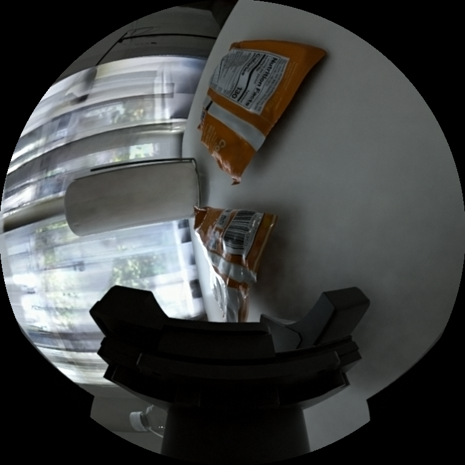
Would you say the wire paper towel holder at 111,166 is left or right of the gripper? left
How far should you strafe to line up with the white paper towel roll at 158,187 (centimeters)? left by 13.2
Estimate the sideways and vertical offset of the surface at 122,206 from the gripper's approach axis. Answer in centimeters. left by 19.6, up by 9.3
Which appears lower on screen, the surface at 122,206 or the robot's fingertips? the robot's fingertips
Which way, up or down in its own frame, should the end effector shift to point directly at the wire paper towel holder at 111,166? up
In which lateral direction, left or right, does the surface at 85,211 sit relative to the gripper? left
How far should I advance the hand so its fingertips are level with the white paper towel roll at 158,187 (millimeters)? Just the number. 159
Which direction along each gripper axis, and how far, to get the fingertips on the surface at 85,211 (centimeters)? left by 26.8, up by 9.6, forward by 9.4
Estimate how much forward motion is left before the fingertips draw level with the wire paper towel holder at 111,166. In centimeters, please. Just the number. 16.1
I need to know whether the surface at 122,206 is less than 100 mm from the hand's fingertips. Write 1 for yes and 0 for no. 0
